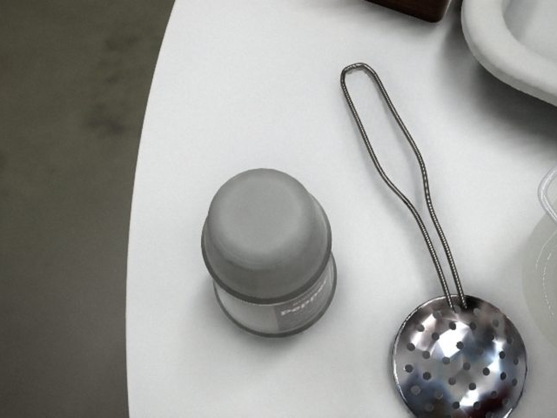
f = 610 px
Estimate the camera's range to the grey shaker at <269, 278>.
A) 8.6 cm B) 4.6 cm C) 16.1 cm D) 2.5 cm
C
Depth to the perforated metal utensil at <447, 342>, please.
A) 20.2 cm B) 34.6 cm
A
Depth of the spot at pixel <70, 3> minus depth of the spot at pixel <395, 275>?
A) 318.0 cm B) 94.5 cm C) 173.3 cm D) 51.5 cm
B
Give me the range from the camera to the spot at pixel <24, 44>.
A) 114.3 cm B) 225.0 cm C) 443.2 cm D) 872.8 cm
A
